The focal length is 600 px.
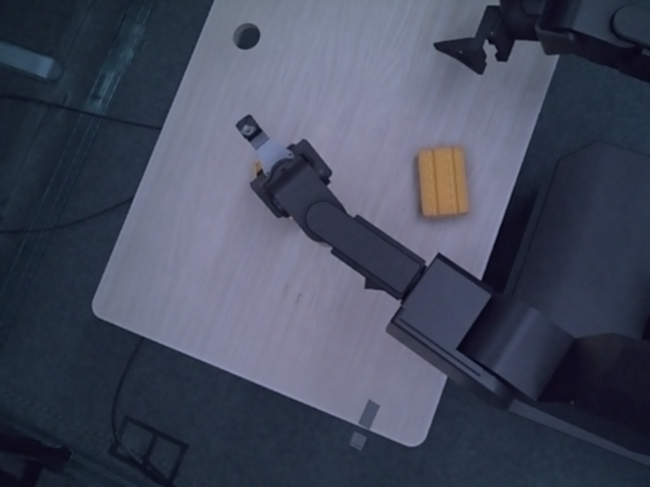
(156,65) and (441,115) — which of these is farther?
(156,65)

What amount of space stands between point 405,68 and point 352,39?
10.6 cm

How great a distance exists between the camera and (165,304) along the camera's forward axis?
1012 millimetres

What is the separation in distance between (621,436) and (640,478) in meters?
1.039

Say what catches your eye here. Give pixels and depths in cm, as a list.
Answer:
- orange rectangular block [444,186]: 93.4 cm

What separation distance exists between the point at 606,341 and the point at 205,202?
0.670m

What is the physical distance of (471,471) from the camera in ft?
4.824

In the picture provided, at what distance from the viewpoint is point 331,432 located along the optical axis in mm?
1540

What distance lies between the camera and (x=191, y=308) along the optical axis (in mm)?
1003

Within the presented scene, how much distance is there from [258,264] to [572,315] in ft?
2.225

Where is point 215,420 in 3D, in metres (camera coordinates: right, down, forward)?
(-0.289, 0.468, 1.595)

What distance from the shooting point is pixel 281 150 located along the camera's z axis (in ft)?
2.703

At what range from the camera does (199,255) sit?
39.95 inches

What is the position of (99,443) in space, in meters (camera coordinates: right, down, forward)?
(-0.614, 0.545, 1.640)

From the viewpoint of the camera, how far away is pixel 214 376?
161.4cm

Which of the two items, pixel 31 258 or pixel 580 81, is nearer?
pixel 580 81

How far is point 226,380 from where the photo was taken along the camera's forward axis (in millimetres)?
1606
